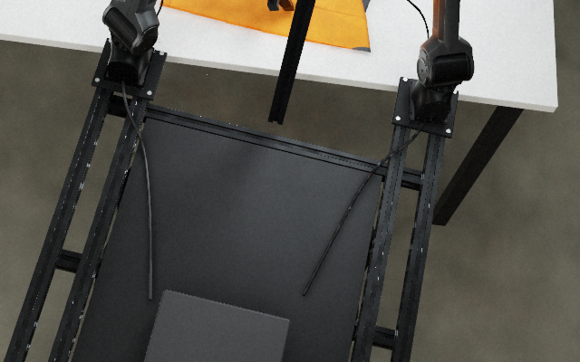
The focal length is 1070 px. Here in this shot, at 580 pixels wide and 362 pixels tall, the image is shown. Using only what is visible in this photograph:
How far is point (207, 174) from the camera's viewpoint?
6.776 feet

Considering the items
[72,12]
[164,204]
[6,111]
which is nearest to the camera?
[164,204]

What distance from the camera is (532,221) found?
115.97 inches

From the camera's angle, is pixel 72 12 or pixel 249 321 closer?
pixel 249 321

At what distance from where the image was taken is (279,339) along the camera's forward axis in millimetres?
1870

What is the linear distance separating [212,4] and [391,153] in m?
0.49

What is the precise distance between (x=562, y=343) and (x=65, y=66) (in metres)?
1.53

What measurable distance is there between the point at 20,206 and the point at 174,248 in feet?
2.99

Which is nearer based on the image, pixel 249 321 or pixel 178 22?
pixel 249 321

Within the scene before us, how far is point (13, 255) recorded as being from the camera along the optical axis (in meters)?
2.70

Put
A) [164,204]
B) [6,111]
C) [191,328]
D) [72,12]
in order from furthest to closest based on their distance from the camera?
1. [6,111]
2. [72,12]
3. [164,204]
4. [191,328]

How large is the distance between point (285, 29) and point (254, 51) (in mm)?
82

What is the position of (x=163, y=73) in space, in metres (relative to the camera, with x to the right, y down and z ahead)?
(-0.352, -0.299, 2.989)

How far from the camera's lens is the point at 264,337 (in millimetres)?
1868

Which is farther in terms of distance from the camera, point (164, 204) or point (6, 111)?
point (6, 111)

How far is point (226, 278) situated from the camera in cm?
197.9

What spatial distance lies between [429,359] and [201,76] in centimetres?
99.8

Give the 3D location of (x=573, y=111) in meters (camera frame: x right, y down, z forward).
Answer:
(0.824, -0.202, 3.120)

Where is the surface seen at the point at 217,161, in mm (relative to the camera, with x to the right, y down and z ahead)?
(-142, -38, 2080)

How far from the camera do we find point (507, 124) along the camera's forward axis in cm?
238.6

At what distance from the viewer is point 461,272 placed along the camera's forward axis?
9.350ft

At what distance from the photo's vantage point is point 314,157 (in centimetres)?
212.0

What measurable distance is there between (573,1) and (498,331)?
112.0 centimetres
